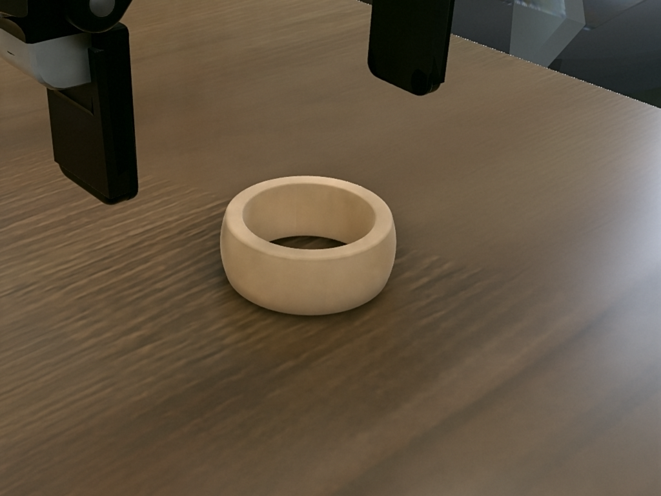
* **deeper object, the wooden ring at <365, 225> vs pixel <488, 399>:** The wooden ring at <365, 225>.
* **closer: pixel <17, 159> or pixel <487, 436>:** Pixel <487, 436>.
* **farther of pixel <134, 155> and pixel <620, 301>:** Pixel <620, 301>.
